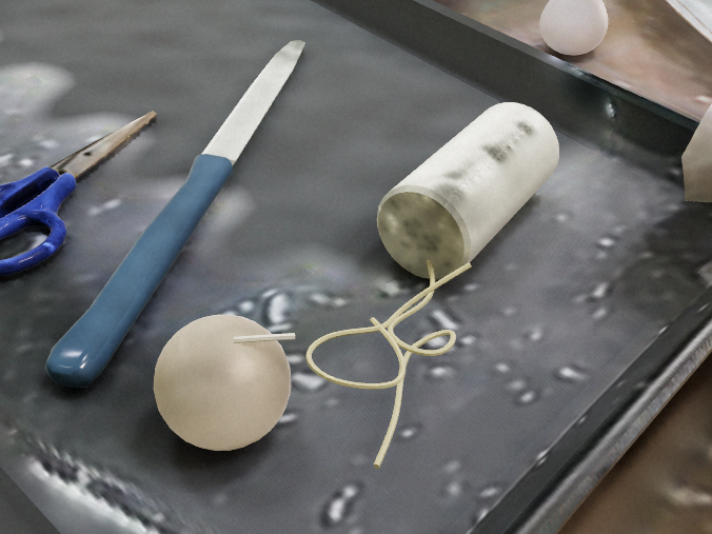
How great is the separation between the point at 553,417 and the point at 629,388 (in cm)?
2.3

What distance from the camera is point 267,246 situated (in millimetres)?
296

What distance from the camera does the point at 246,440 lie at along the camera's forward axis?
21.7 centimetres

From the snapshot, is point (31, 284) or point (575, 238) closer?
point (31, 284)

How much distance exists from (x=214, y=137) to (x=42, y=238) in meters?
0.079

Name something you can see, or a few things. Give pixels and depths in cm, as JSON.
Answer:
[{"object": "off-white ball", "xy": [565, 25], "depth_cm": 42.3}, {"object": "cream ball", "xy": [230, 393], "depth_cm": 20.8}, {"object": "white cylinder", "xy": [427, 204], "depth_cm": 27.0}, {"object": "knife", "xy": [106, 310], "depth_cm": 25.2}, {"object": "blue scissors", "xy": [2, 206], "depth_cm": 29.4}]

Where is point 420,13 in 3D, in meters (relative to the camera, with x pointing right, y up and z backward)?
(0.031, 0.121, -0.423)

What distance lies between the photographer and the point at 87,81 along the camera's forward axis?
0.377 m

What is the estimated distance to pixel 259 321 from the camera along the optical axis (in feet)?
0.877

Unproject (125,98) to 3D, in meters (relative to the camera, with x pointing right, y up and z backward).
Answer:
(-0.096, 0.070, -0.368)

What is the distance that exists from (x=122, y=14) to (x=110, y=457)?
0.276 metres

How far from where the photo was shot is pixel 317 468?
0.742 feet

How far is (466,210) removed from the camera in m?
0.270

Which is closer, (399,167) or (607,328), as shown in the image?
(607,328)

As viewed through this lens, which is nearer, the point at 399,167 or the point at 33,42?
the point at 399,167

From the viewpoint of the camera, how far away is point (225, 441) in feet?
0.702

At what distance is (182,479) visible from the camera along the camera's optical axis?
0.723 feet

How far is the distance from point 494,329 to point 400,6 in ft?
0.708
